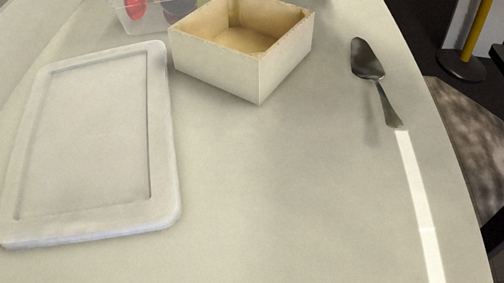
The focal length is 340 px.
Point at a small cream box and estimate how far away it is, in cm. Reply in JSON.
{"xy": [244, 30], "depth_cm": 48.5}
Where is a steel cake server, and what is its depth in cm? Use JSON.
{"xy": [361, 64], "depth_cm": 43.6}
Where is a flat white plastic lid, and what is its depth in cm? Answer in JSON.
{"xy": [92, 117], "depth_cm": 36.8}
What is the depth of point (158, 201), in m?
0.293
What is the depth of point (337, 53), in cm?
45.6
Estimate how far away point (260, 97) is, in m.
0.381
